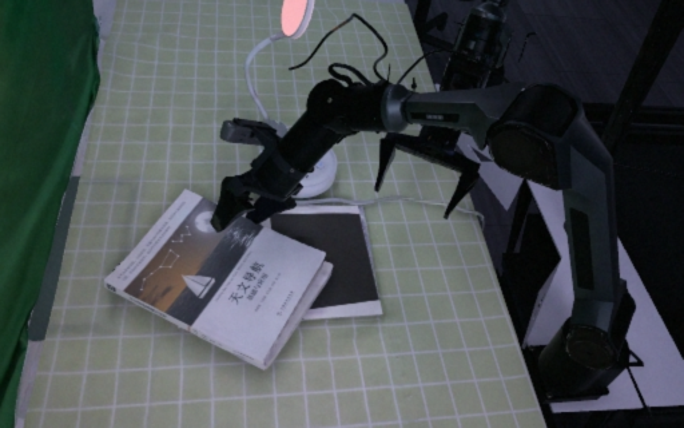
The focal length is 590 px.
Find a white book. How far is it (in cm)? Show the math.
Location: (203, 290)
Edge pixels: (145, 234), (295, 311)
Apparent span = √((295 - 145)² + (311 - 234)²) = 169 px
Physical span ≈ 24.3 cm
Depth = focal length × physical span / apparent span = 590 × 24.3 / 169 = 84.8 cm
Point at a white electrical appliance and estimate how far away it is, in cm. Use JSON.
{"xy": [301, 15], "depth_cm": 76.1}
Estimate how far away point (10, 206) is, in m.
0.754
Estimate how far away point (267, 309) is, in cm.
78.6
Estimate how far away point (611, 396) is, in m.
0.841
